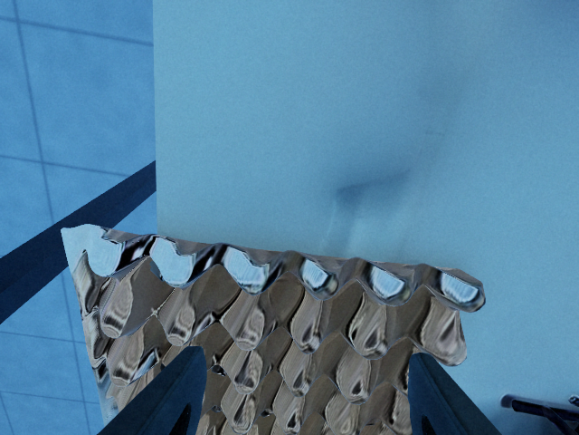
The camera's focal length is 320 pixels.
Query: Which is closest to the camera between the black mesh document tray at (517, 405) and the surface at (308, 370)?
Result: The surface at (308, 370).
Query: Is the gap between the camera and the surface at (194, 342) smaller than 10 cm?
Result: No.
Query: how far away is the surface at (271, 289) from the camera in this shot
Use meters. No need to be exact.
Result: 0.27 m.
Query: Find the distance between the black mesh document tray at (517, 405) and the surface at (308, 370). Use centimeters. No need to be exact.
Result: 23 cm.
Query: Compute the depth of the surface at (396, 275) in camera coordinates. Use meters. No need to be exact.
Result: 0.23 m.
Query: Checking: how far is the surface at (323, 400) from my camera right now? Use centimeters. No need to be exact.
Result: 30 cm.
